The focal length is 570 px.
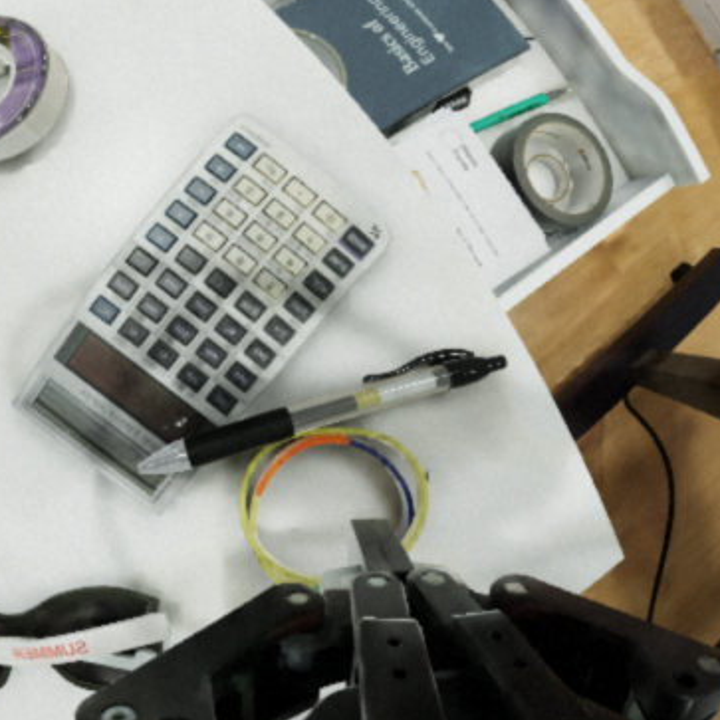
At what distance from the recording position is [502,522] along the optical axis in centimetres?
23.7

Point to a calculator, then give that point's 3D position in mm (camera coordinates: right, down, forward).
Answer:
(201, 286), at (-53, -26, 190)

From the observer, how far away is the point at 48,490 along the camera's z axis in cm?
19.4

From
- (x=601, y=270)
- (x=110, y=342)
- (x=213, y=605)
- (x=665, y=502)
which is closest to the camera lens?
(x=110, y=342)

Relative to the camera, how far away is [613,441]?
1.117 meters

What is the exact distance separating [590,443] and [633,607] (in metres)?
0.460

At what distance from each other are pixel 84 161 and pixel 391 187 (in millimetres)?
113

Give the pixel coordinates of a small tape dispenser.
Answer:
[14, 123]

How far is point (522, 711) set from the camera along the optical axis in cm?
7.1

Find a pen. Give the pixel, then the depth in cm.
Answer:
(242, 439), 18.7 cm

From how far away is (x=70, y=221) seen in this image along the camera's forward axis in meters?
0.189

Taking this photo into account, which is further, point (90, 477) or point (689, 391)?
point (689, 391)

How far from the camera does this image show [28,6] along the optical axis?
17.6 cm

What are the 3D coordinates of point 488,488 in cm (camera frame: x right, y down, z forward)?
(5.5, 5.2, 23.3)

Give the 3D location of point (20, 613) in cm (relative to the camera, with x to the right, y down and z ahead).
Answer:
(-14.3, 10.2, 19.2)

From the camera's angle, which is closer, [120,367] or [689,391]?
[120,367]

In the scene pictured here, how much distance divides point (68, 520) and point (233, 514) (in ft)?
0.220

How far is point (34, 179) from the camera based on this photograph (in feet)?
0.604

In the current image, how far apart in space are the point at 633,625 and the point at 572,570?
159 mm

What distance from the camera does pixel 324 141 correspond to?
0.206 meters
